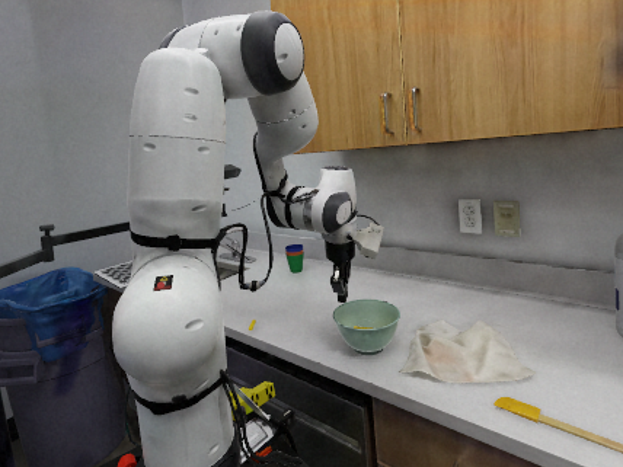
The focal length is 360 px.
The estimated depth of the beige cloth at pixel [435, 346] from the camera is 89 centimeters.
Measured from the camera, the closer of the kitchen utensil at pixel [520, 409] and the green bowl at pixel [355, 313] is the kitchen utensil.
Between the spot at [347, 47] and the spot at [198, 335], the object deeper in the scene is the spot at [347, 47].
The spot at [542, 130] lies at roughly 74 centimeters from the camera.
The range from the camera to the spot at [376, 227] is 91 centimeters.
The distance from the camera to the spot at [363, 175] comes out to 144 centimeters.
